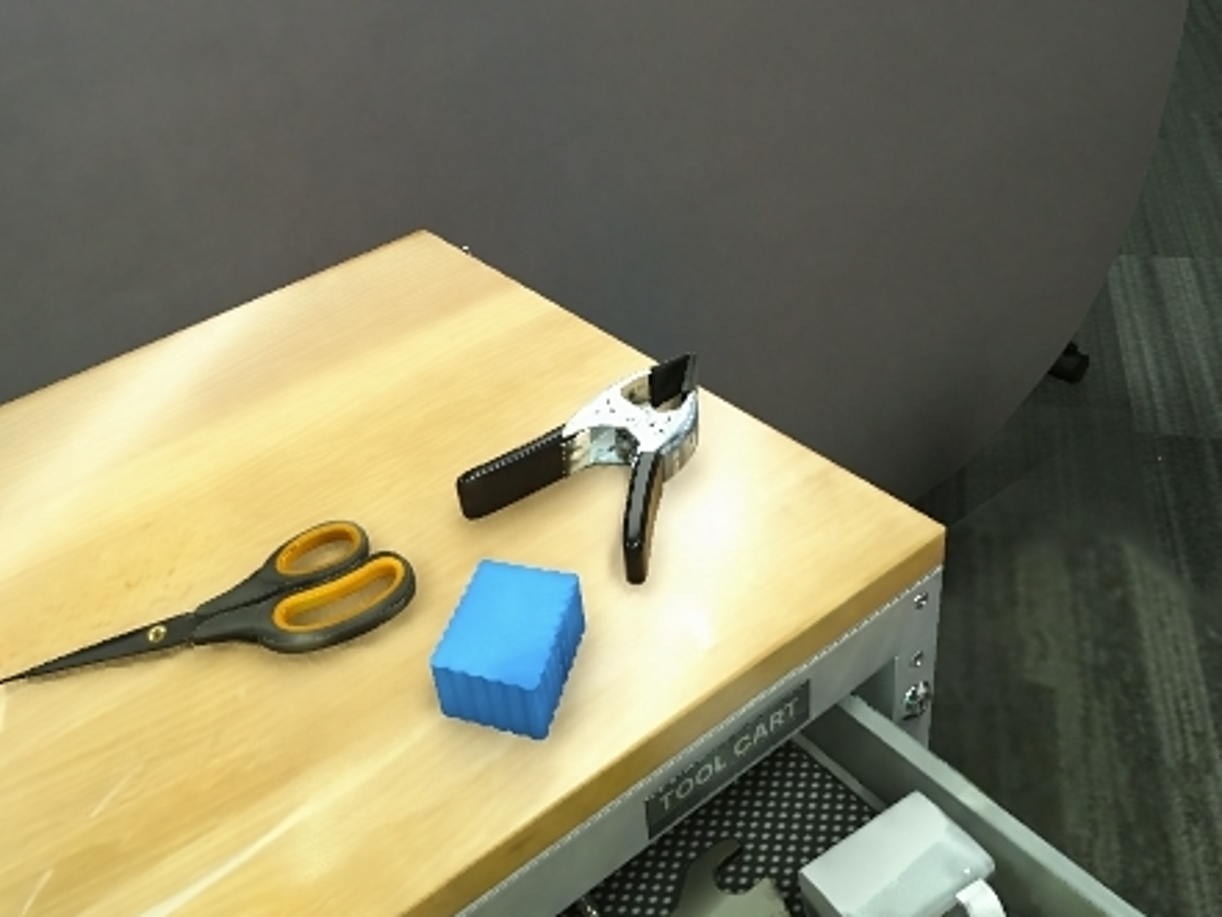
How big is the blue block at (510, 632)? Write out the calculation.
True size ≈ 6.7 cm
Edge pixels: (480, 725), (532, 567)
Size in pixels = sqrt((532 - 480)^2 + (725 - 567)^2) = 166 px
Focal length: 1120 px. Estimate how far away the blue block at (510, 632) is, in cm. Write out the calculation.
Depth = focal length * true size / size in pixels = 1120 * 6.7 / 166 = 45.2 cm
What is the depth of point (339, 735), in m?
0.452
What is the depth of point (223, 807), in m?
0.431
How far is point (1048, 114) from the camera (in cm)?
158.7
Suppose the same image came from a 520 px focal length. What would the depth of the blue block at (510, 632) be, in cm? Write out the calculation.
Depth = focal length * true size / size in pixels = 520 * 6.7 / 166 = 21.0 cm
